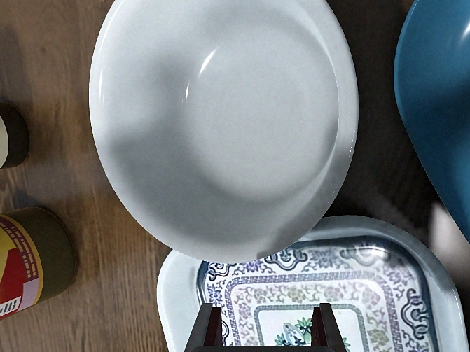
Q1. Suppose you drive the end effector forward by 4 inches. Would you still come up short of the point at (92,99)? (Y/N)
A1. N

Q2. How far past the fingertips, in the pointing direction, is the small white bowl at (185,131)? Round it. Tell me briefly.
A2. Roughly 4 inches.

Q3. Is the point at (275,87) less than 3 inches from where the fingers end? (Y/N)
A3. N

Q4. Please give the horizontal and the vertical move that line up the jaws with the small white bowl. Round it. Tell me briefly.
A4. Approximately 2 inches to the left and 2 inches up.

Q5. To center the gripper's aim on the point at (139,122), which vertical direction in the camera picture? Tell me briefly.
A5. Needs to go up.

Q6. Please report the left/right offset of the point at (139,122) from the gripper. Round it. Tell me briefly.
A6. Something like 2 inches to the left.

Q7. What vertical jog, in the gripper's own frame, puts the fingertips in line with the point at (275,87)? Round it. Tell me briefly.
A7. You'd move 3 inches up.

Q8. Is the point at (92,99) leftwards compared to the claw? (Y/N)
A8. Y

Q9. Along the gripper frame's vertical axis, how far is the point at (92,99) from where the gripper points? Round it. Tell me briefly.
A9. Go 3 inches up.

